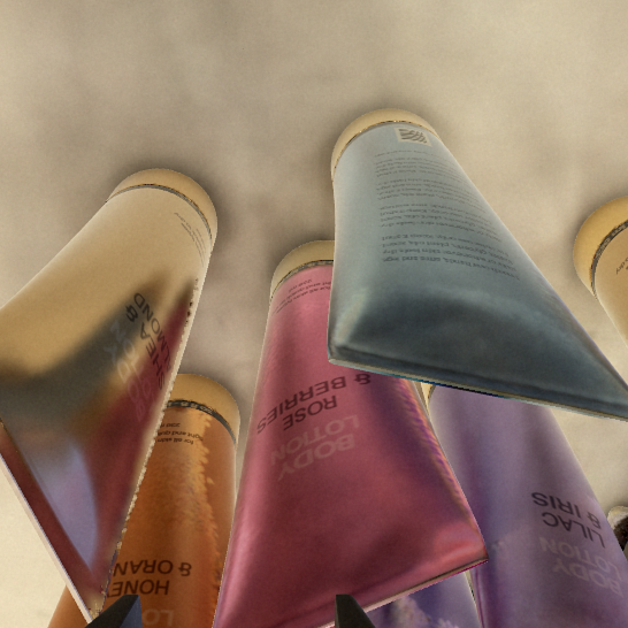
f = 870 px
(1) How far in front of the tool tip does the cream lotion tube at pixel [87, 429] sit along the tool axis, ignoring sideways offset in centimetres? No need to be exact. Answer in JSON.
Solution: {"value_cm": 6}
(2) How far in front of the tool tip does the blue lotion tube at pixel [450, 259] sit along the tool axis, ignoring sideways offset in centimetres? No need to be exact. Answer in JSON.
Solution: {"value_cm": 8}
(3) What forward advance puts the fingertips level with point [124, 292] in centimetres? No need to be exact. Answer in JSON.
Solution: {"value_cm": 10}
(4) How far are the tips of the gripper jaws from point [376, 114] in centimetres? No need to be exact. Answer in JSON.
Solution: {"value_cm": 23}
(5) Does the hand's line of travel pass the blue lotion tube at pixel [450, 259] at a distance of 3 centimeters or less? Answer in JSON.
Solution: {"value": false}
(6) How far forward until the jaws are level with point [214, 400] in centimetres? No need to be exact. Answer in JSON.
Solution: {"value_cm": 22}
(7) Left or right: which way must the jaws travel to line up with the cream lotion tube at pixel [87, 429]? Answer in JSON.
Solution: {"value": "left"}
